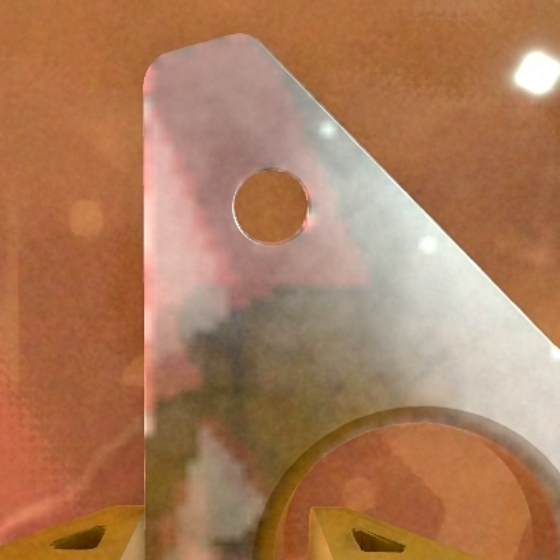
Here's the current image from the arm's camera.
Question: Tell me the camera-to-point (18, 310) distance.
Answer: 6.1 inches

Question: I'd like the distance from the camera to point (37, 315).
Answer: 6.1 inches

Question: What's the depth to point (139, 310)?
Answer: 6.2 inches

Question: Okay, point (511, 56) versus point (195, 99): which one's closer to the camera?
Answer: point (195, 99)

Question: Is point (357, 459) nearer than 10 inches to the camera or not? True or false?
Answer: true

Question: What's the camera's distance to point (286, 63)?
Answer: 5.9 inches

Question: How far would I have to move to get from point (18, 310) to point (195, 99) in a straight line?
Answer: 3.9 inches

